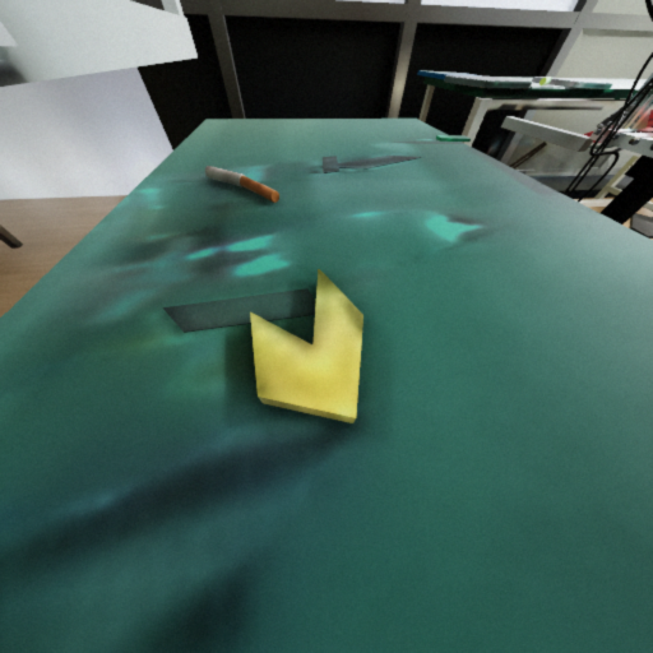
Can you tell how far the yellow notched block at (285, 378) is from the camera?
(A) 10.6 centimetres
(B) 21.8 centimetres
(A)
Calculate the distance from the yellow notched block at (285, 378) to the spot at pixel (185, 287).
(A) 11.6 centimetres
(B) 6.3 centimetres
(A)
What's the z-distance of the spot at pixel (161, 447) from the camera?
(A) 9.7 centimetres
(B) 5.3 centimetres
(A)
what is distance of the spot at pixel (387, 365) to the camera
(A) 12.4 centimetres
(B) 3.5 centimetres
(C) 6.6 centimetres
(A)
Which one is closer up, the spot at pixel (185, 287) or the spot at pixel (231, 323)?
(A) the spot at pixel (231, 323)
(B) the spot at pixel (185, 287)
(A)
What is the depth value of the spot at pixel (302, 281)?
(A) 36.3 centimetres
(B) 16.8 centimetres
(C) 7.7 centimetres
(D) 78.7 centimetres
(B)
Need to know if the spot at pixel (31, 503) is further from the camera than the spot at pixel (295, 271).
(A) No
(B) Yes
(A)
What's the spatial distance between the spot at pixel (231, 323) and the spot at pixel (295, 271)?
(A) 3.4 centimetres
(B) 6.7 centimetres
(B)
